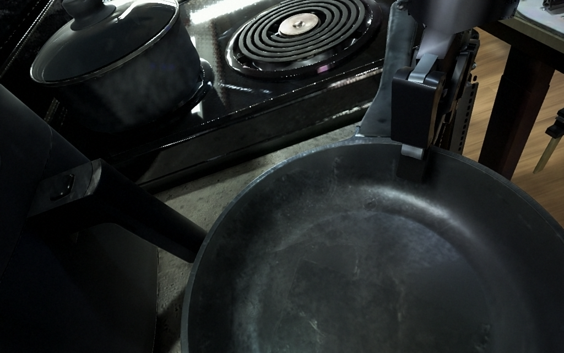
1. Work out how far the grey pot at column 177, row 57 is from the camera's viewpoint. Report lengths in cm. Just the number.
38.8
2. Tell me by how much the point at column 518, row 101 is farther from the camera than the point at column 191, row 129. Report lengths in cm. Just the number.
32.3
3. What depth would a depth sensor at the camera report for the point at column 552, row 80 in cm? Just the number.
147.9
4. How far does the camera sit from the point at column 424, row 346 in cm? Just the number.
23.8
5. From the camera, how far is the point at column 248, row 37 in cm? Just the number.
48.6
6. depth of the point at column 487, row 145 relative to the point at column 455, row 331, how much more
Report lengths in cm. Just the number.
62.5
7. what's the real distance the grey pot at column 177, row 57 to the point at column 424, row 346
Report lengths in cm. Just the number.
38.1
